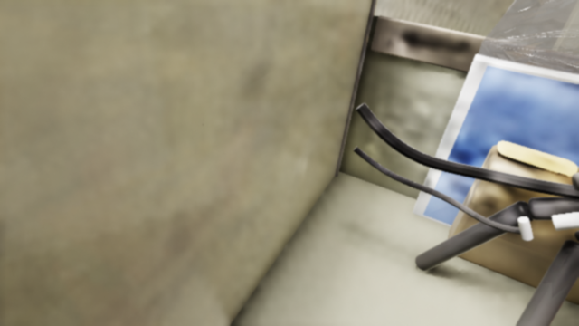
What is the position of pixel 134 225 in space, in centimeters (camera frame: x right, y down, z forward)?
(-5.2, 2.1, 11.7)

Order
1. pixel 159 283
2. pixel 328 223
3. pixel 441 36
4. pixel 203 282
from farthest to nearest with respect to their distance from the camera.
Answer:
pixel 328 223, pixel 441 36, pixel 203 282, pixel 159 283

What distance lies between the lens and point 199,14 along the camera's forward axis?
11.1cm

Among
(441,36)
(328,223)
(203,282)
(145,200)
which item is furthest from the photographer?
(328,223)

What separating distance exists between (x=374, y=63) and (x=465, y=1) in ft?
1.122

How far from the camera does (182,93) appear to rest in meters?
0.116

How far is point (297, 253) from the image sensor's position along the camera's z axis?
297mm

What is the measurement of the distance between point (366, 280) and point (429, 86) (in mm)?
177

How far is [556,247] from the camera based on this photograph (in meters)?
0.264

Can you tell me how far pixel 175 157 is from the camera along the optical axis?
0.124 m

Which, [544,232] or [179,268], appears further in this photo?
[544,232]

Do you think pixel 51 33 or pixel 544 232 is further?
pixel 544 232

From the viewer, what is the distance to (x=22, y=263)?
85mm

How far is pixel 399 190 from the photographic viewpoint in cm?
37.6

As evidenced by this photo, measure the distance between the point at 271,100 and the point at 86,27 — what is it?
10.8 cm

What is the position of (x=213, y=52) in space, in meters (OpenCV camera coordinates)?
(-0.027, -0.039, 0.124)

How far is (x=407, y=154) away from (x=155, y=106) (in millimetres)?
179

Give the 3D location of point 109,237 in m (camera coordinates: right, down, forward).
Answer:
(-0.056, 0.023, 0.108)

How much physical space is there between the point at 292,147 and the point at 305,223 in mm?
117

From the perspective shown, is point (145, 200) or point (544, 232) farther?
point (544, 232)

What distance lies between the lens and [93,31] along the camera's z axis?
0.081m

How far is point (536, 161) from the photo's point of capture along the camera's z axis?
10.05 inches

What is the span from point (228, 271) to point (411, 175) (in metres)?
0.231
